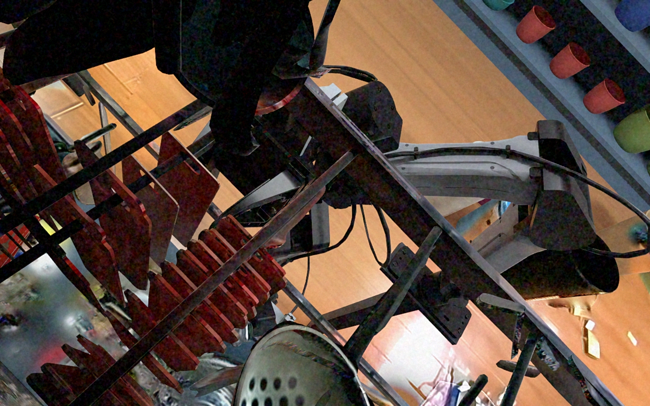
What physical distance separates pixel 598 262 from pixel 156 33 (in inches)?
71.93

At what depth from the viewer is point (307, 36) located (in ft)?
0.49

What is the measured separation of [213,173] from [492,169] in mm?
794

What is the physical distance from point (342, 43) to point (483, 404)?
5.572 ft

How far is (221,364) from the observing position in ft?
3.04

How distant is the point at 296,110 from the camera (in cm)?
24.5

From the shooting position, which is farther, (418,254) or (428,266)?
(428,266)

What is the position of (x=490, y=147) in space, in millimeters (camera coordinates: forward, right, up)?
(398, 173, 58)

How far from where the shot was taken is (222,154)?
14.84 inches

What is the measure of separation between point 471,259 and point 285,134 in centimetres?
20.7

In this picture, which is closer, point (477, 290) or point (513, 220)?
point (477, 290)

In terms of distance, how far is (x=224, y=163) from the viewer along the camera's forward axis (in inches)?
14.69

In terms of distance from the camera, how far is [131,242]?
24.4 cm

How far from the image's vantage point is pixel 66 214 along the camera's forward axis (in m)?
0.19

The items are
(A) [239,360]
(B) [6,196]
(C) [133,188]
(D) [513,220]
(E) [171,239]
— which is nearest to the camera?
(B) [6,196]

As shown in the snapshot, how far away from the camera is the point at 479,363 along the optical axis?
1495 mm

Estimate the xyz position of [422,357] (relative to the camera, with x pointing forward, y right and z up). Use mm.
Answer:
(1403, 358, -570)
